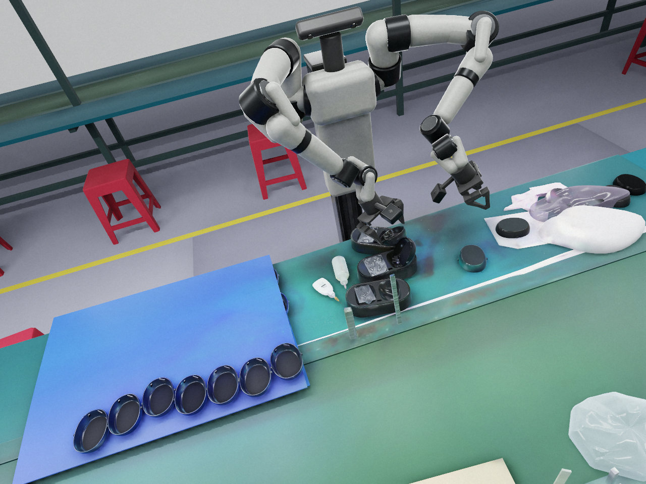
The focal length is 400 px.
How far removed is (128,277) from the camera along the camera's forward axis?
2.52 meters

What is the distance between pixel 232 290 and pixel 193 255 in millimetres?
1488

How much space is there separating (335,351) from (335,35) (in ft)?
2.74

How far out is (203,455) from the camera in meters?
0.88

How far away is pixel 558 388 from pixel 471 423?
20.8 cm

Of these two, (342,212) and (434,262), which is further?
(342,212)

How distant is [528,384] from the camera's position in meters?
0.88

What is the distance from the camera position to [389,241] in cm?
117.3

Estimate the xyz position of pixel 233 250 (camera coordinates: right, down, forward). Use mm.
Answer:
(-565, 53, 2541)

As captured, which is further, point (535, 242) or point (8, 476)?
point (535, 242)

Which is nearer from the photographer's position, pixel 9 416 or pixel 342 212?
pixel 9 416

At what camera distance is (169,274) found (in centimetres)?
247.4

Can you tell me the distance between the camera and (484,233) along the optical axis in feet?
4.05

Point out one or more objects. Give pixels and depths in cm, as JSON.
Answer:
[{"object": "black oval shell", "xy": [393, 232], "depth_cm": 124.9}, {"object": "dark oval shell", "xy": [86, 432], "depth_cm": 93.7}, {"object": "white sheet", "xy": [513, 243], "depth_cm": 118.3}]

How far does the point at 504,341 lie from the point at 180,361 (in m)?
0.81

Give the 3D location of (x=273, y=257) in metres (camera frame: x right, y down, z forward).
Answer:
(-0.301, 0.096, 2.429)

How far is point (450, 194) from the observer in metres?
2.59

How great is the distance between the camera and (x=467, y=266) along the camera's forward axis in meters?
1.13
